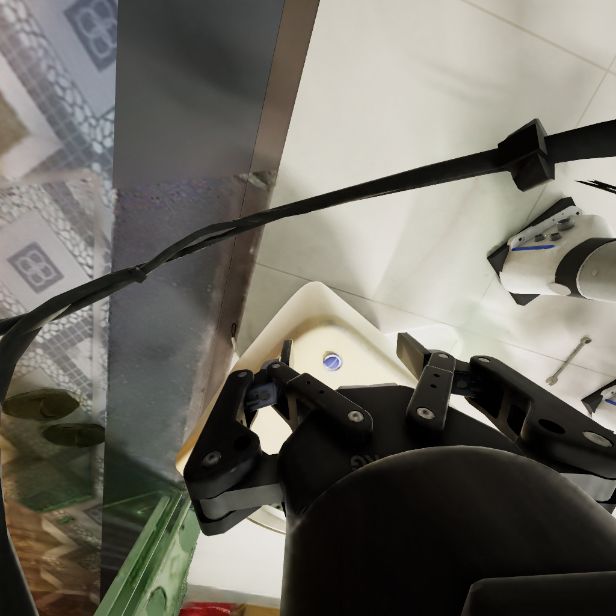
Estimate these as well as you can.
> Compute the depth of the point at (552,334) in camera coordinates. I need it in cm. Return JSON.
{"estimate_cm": 56.8}
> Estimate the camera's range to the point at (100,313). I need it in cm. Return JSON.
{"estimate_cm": 60.1}
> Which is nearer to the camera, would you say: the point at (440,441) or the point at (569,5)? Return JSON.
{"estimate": "point at (440,441)"}
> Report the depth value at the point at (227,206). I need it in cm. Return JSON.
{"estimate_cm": 47.0}
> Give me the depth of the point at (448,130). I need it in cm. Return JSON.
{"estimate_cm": 43.2}
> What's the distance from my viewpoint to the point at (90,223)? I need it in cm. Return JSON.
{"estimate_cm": 53.3}
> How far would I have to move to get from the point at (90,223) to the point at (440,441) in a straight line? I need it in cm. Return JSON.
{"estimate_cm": 83.7}
